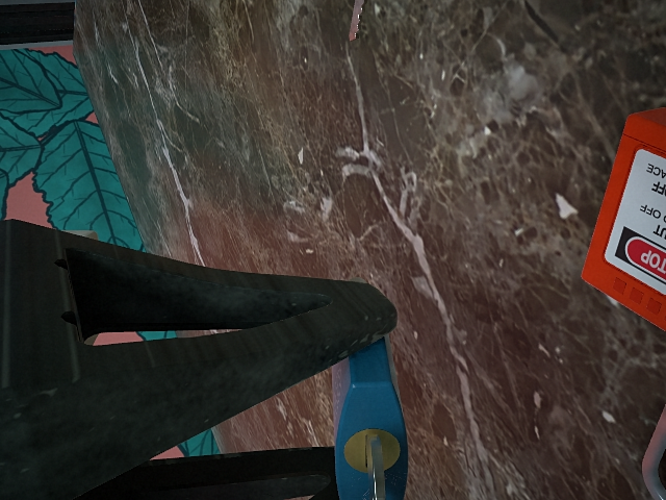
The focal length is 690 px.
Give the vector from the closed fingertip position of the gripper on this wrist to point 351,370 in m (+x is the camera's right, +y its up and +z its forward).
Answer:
(0.003, 0.032, 0.033)

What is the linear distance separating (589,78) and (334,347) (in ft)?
0.383

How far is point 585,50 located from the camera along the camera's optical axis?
19.0cm

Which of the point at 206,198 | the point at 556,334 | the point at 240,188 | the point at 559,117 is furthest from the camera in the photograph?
the point at 206,198

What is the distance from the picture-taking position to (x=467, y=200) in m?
0.245

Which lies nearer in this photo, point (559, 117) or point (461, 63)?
point (559, 117)

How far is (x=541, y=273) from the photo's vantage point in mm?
222

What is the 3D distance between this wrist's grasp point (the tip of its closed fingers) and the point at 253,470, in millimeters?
67

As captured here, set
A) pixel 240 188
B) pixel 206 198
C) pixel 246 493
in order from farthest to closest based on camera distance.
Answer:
pixel 206 198 > pixel 240 188 > pixel 246 493

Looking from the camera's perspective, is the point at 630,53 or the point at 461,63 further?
the point at 461,63

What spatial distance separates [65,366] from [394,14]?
203mm

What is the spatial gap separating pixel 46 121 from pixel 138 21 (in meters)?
0.260

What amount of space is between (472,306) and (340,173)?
0.310ft

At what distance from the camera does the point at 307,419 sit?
0.408 m

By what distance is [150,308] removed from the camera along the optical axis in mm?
137

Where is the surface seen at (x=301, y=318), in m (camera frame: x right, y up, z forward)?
(-0.006, -0.012, 0.126)

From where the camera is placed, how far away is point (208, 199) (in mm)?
469

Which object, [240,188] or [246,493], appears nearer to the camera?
[246,493]

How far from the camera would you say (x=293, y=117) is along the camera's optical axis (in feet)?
1.117

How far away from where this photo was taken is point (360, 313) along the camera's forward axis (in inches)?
5.15

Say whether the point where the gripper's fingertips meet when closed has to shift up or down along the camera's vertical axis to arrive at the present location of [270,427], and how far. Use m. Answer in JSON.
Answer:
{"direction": "down", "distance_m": 0.066}

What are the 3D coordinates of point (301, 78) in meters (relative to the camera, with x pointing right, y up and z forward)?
(-0.015, 0.081, 0.326)

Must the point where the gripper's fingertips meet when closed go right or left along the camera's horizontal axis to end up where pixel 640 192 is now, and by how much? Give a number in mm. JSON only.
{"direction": "right", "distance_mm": 72}

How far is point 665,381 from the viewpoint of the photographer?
19.2 centimetres

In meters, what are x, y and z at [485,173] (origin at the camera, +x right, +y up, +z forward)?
(0.052, 0.026, 0.234)

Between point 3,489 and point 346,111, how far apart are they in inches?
9.23

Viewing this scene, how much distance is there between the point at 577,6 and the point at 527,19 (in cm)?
1.8
